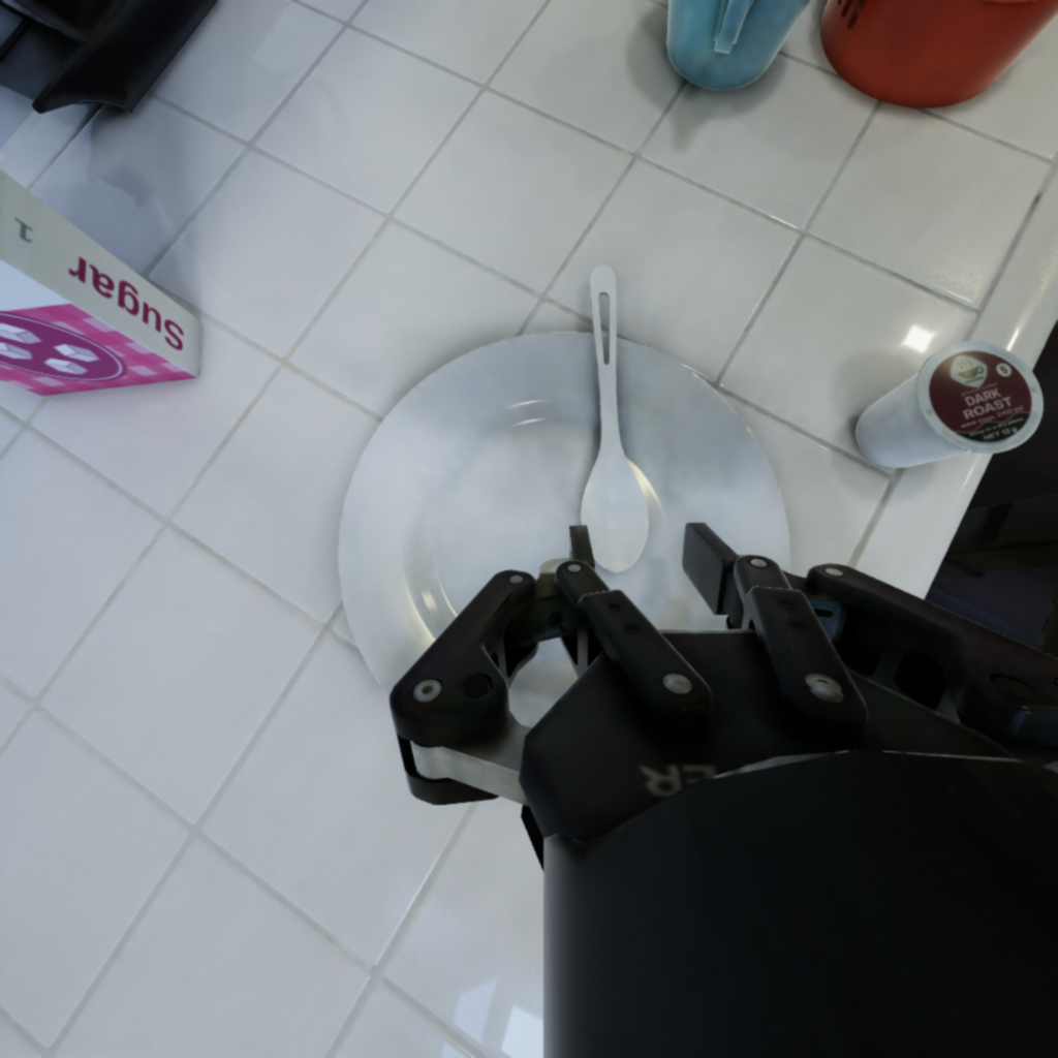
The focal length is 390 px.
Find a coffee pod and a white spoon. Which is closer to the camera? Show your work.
Coffee pod: at (985, 378), depth ≈ 16.6 cm
White spoon: at (620, 548), depth ≈ 19.6 cm
Compare the depths: 16.6 < 19.6
Closer to the camera: coffee pod
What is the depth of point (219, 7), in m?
0.28
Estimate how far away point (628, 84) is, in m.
0.25
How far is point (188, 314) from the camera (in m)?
0.23
